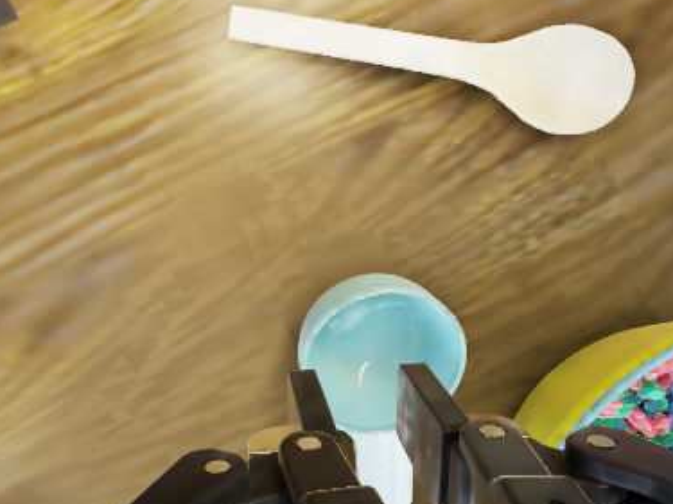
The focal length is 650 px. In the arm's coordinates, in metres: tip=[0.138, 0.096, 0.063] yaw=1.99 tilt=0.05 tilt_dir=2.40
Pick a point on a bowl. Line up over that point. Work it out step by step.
Bowl: pixel (603, 400)
Spot straight below the gripper: (316, 334)
Error right in the picture ≈ 0.084 m
Error up in the picture ≈ -0.016 m
Picture right, in the arm's axes = (cos(yaw), sin(yaw)) = (cos(1.99), sin(1.99)) = (-0.407, 0.913)
Picture up, in the arm's axes = (-sin(yaw), cos(yaw)) = (-0.913, -0.407)
Move = error right × picture right + error up × picture up = 0.084 × (-0.407, 0.913) + (-0.016) × (-0.913, -0.407) = (-0.020, 0.083) m
Target = tip + move = (0.138, 0.096) + (-0.020, 0.083) = (0.118, 0.179) m
Distance to move = √((-0.020)² + 0.083²) = 0.085 m
Lined up before the move (within 0.02 m)? 0.085 ≥ 0.02, so no
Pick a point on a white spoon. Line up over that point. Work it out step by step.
White spoon: pixel (551, 74)
Spot straight below the gripper: (316, 334)
Error right in the picture ≈ 0.095 m
Error up in the picture ≈ 0.083 m
Picture right, in the arm's axes = (cos(yaw), sin(yaw)) = (cos(1.99), sin(1.99)) = (-0.407, 0.913)
Picture up, in the arm's axes = (-sin(yaw), cos(yaw)) = (-0.913, -0.407)
Move = error right × picture right + error up × picture up = 0.095 × (-0.407, 0.913) + 0.083 × (-0.913, -0.407) = (-0.114, 0.053) m
Target = tip + move = (0.138, 0.096) + (-0.114, 0.053) = (0.024, 0.149) m
Distance to move = √((-0.114)² + 0.053²) = 0.126 m
Lined up before the move (within 0.02 m)? 0.126 ≥ 0.02, so no
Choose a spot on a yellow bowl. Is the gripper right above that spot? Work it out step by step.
Yellow bowl: pixel (559, 388)
Spot straight below the gripper: (316, 334)
Error right in the picture ≈ 0.091 m
Error up in the picture ≈ -0.029 m
Picture right, in the arm's axes = (cos(yaw), sin(yaw)) = (cos(1.99), sin(1.99)) = (-0.407, 0.913)
Picture up, in the arm's axes = (-sin(yaw), cos(yaw)) = (-0.913, -0.407)
Move = error right × picture right + error up × picture up = 0.091 × (-0.407, 0.913) + (-0.029) × (-0.913, -0.407) = (-0.011, 0.095) m
Target = tip + move = (0.138, 0.096) + (-0.011, 0.095) = (0.127, 0.191) m
Distance to move = √((-0.011)² + 0.095²) = 0.096 m
Lined up (within 0.02 m)? 0.096 ≥ 0.02, so no
